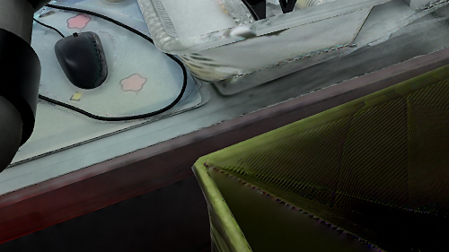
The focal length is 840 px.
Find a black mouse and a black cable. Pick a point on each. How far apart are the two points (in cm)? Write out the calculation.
Black mouse: at (82, 47), depth ≈ 113.5 cm
Black cable: at (174, 102), depth ≈ 107.4 cm
Gap in the image plane ≈ 14.6 cm
Depth gap = 113.5 - 107.4 = 6.1 cm
Straight-line distance = sqrt(gap in the image plane^2 + depth gap^2) = sqrt(14.6^2 + 6.1^2) = 15.8 cm
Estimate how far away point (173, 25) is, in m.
1.215
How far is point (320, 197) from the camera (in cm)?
111.8
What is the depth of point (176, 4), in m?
1.257
